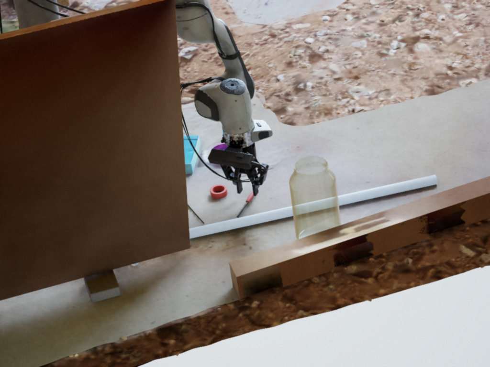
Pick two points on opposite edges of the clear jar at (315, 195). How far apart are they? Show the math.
True span ≈ 12.3 cm
Opposite edges: (291, 199), (337, 193)
Span in the image = √((337 - 291)² + (199 - 193)²) = 46 px
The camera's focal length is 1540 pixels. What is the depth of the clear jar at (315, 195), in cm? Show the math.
Distance from the camera = focal length · true span / span in the image = 1540 · 12.3 / 46 = 411.8 cm
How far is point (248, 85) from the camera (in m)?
4.205
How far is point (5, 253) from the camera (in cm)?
388.1
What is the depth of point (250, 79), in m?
4.210
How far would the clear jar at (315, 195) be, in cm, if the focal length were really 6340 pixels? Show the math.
Distance from the camera = focal length · true span / span in the image = 6340 · 12.3 / 46 = 1695.3 cm
